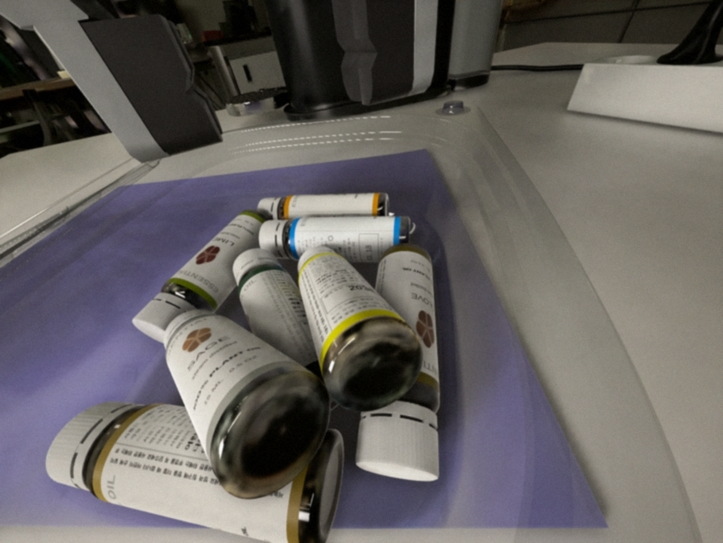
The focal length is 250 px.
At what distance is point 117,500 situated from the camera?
6.3cm

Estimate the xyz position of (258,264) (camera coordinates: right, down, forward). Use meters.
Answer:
(-0.046, -0.003, 0.113)

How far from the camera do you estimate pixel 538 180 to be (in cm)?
18.6

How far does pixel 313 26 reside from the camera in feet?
1.002

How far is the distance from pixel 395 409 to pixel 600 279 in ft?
0.397

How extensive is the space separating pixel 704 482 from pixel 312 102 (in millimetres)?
447

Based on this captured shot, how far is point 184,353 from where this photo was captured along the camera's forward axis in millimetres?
69

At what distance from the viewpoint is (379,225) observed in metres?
0.120

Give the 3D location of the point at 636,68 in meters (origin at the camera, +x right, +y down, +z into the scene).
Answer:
(0.243, -0.179, 0.223)

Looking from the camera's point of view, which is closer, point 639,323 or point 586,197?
point 639,323

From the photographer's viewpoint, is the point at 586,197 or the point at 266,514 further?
the point at 586,197

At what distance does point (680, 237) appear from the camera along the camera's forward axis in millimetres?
131

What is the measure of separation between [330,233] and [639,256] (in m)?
0.153

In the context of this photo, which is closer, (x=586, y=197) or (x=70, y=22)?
(x=70, y=22)

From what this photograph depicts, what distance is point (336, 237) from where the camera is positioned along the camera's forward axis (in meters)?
0.123

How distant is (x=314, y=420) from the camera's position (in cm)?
5.4

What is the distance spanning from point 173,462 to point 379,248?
0.099 meters
